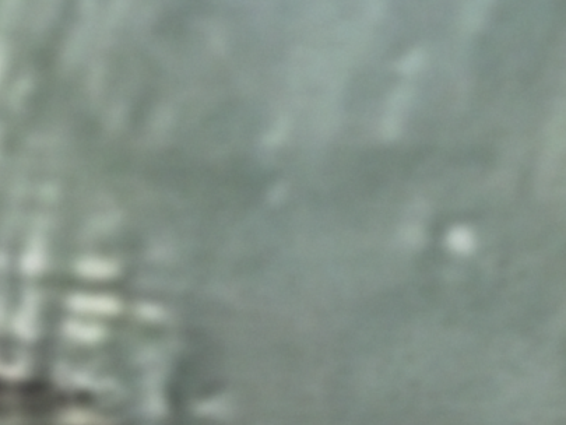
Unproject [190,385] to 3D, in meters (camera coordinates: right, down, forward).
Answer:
(-0.005, 0.010, 0.099)

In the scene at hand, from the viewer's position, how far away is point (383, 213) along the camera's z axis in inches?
3.73

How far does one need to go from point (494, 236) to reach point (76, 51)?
2.6cm

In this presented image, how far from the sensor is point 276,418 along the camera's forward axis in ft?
0.328

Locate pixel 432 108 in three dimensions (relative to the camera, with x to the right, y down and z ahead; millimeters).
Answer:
(8, -6, 92)

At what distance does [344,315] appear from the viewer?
0.319ft

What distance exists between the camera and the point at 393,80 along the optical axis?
0.091m

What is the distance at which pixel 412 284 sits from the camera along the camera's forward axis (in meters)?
0.097

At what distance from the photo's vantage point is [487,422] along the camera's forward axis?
0.331 ft

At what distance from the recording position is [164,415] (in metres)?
0.100

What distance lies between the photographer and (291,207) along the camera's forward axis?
94mm

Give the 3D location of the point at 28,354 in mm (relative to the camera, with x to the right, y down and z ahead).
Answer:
(-15, 8, 98)

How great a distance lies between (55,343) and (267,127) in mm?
18

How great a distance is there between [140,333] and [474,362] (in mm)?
20

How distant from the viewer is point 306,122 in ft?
0.303
